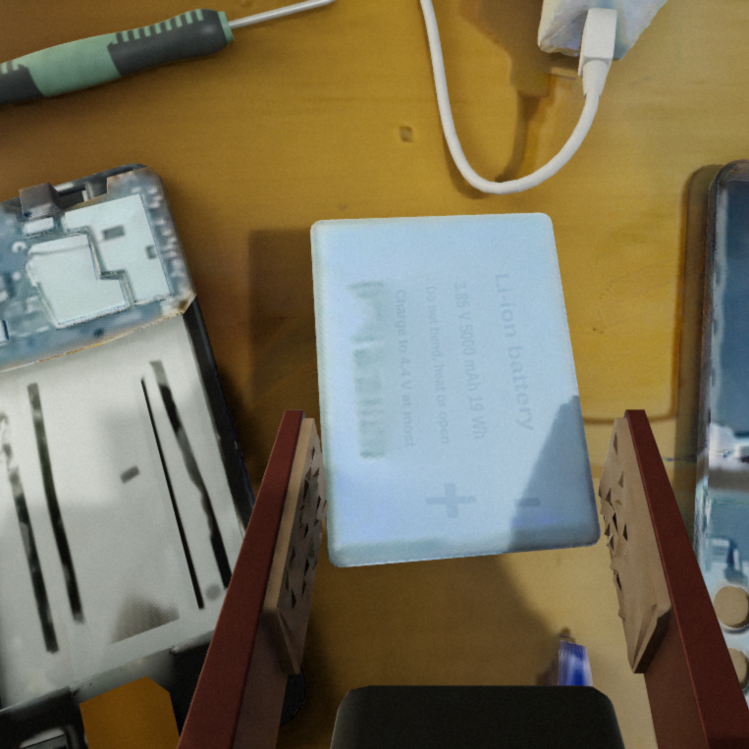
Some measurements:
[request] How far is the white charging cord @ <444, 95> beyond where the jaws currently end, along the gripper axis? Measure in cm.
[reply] Counting only the direction the gripper points, the white charging cord @ <444, 95> is ahead of the jaw tips by 13.3 cm.
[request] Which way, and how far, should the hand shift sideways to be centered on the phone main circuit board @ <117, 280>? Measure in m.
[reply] The lateral shift required before the jaws line up with the phone main circuit board @ <117, 280> is 0.096 m to the left.
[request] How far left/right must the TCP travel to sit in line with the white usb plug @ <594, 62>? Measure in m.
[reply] Lining my fingers up with the white usb plug @ <594, 62> takes a sideways move of 0.036 m to the right.
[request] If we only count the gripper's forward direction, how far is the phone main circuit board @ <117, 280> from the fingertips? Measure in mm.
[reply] In the gripper's forward direction, the gap from the tips to the phone main circuit board @ <117, 280> measures 71 mm.
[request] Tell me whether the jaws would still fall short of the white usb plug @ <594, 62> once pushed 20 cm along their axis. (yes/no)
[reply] No.
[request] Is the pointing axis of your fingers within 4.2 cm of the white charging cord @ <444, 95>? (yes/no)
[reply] Yes.
